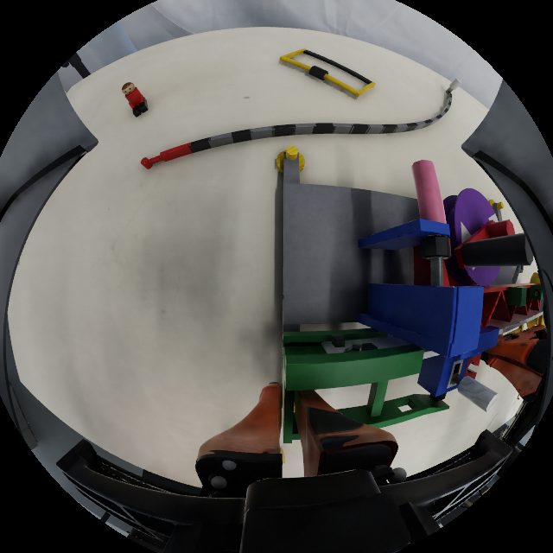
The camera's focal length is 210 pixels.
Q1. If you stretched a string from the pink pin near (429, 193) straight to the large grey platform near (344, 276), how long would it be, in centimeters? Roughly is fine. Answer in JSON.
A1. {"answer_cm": 8}

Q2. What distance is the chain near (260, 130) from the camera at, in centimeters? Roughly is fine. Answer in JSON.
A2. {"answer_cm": 15}

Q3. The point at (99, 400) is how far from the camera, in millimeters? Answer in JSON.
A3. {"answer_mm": 152}

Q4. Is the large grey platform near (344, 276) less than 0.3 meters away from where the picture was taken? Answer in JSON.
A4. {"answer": true}

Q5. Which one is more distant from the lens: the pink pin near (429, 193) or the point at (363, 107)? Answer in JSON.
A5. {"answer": "point at (363, 107)"}

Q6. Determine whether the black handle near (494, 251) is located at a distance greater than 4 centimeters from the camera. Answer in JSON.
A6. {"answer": true}

